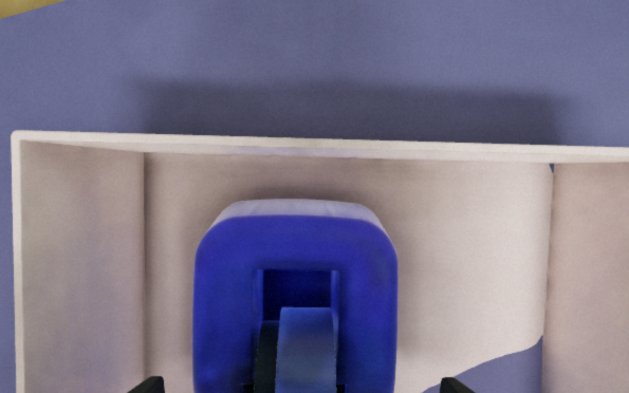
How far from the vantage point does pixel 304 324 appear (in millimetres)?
101

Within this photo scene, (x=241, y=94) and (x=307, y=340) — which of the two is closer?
(x=307, y=340)

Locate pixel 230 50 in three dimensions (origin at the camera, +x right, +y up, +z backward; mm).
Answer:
(-29, 51, -148)

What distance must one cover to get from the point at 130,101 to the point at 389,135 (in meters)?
0.09

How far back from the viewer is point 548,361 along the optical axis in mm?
155

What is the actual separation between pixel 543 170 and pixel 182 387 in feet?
0.50

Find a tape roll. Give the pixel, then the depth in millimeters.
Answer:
(297, 351), 94 millimeters

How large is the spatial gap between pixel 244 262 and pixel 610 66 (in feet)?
0.47

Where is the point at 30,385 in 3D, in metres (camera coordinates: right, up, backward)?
(-0.059, -0.039, -0.089)

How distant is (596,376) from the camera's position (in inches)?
5.11

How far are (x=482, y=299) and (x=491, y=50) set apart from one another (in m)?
0.09

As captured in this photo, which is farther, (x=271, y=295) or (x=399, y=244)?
(x=399, y=244)

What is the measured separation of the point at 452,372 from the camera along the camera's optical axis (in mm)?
158

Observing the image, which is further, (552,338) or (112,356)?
(552,338)

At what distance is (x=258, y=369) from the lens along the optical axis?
0.311ft

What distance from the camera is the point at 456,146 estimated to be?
86 mm

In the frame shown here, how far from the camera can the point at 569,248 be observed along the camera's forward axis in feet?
0.47

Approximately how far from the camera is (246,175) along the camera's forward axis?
15.1cm
